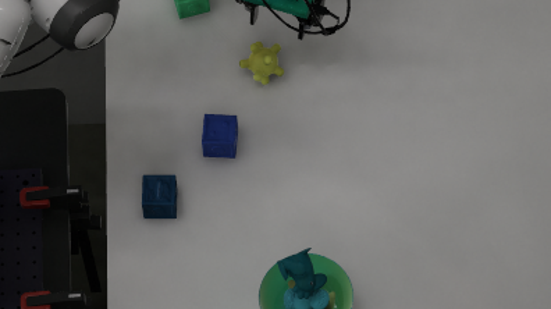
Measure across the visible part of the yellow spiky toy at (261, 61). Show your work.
Physical span: about 6.6 cm
Opposite edges: (261, 43), (261, 83)
Span in pixels = 83 - 43 = 40 px
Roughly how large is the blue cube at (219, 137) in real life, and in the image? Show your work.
Physical span: about 7.2 cm
Opposite edges: (219, 114), (219, 157)
Span in pixels = 157 - 114 = 43 px
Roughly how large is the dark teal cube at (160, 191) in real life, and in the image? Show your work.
Physical span: about 7.1 cm
Opposite edges: (160, 175), (160, 218)
Span in pixels = 218 - 175 = 43 px
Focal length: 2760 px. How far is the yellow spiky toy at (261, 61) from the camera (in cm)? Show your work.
Distance = focal length * physical span / span in pixels = 2760 * 6.6 / 40 = 455.4 cm
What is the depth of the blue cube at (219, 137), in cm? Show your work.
Distance = focal length * physical span / span in pixels = 2760 * 7.2 / 43 = 462.1 cm
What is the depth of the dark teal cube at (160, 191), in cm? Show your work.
Distance = focal length * physical span / span in pixels = 2760 * 7.1 / 43 = 455.7 cm
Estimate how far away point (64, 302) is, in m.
4.277
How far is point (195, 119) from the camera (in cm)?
458.2
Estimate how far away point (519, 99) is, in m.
4.570
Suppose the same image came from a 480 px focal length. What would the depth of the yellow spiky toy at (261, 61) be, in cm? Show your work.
Distance = focal length * physical span / span in pixels = 480 * 6.6 / 40 = 79.2 cm
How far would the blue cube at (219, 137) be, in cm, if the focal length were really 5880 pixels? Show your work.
Distance = focal length * physical span / span in pixels = 5880 * 7.2 / 43 = 984.6 cm
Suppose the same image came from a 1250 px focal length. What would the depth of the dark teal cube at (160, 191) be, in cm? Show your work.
Distance = focal length * physical span / span in pixels = 1250 * 7.1 / 43 = 206.4 cm
